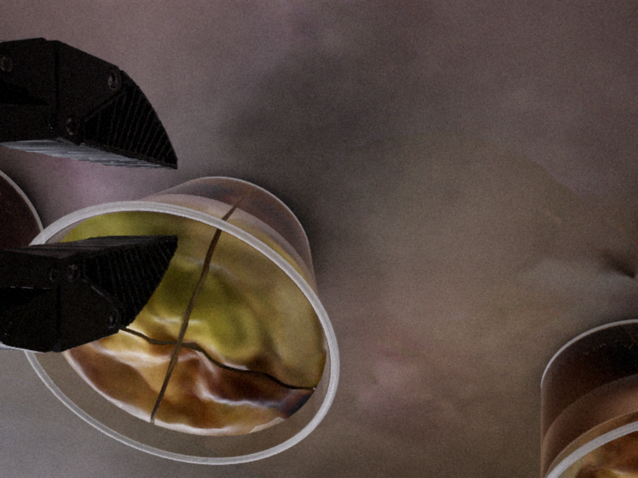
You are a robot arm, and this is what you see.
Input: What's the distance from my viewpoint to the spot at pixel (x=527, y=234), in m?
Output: Around 0.264 metres
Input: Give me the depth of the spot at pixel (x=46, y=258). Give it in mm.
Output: Around 121 millimetres
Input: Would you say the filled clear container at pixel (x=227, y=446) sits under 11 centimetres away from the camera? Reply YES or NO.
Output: NO
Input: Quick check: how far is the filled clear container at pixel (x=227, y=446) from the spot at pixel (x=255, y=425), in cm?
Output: Around 2.0 centimetres
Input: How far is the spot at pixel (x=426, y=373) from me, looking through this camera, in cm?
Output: Around 31.9 centimetres
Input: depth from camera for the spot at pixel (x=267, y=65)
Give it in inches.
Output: Around 9.4 inches
